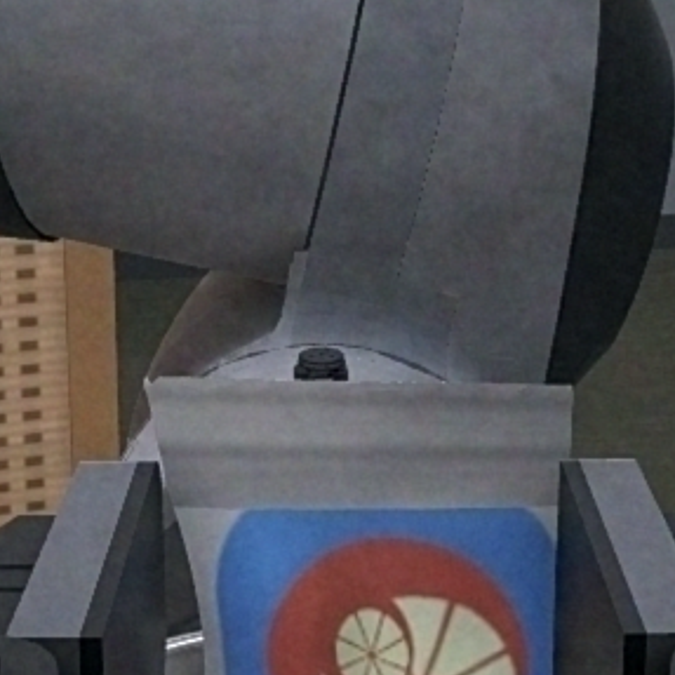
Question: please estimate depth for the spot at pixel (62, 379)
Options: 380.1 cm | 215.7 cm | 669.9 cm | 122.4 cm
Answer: 122.4 cm

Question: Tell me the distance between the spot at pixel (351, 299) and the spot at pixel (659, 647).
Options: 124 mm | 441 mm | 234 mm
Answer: 234 mm

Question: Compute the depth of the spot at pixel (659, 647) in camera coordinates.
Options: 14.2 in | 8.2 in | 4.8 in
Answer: 4.8 in

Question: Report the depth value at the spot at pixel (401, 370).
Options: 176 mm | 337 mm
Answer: 337 mm

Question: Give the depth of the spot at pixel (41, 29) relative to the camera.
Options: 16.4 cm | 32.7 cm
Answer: 32.7 cm

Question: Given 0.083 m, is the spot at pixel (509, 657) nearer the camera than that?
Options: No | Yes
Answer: No

